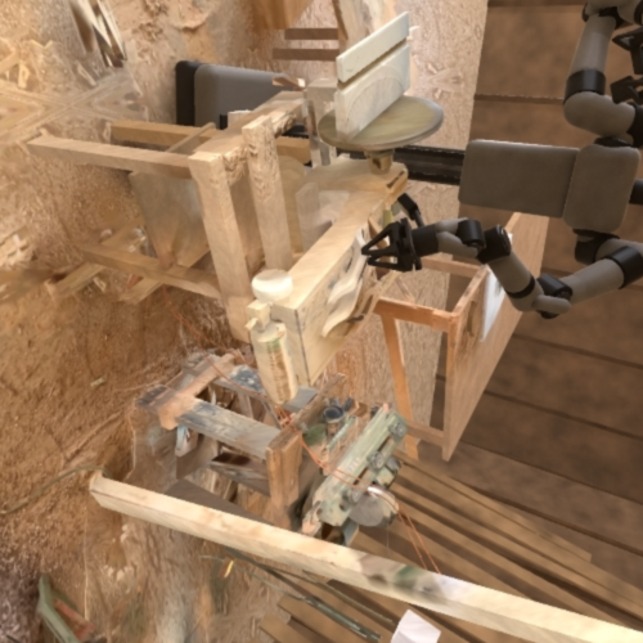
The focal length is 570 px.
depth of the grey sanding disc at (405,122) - 1.18 meters.
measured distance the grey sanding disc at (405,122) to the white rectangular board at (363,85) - 0.12 meters.
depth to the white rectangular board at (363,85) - 1.13 meters.
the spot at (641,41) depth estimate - 1.15 meters.
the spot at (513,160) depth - 1.50 meters.
